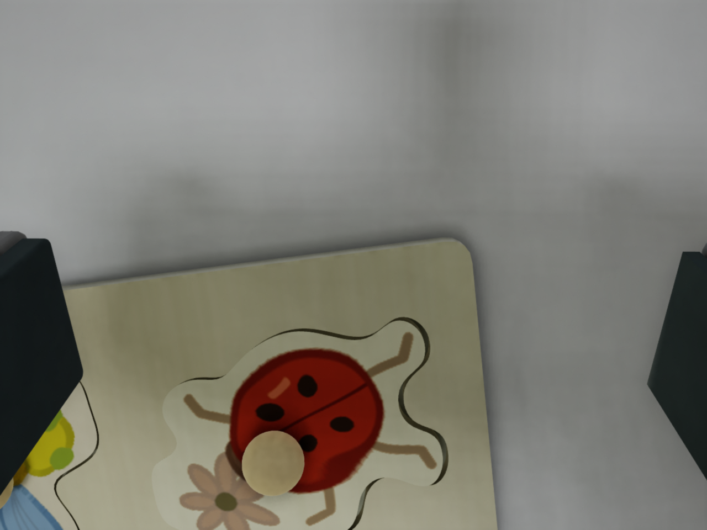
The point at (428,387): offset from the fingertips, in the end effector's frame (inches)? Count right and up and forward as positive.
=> 0.5, -1.5, 1.3
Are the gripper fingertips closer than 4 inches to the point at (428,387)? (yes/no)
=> yes
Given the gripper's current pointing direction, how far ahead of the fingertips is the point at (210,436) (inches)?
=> 1.1
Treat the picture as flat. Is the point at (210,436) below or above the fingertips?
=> below
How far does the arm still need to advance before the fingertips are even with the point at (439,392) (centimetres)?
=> 3.2
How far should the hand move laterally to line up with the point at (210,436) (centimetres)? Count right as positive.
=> -3.2
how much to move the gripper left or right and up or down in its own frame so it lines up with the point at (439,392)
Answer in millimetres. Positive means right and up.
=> 16, -39
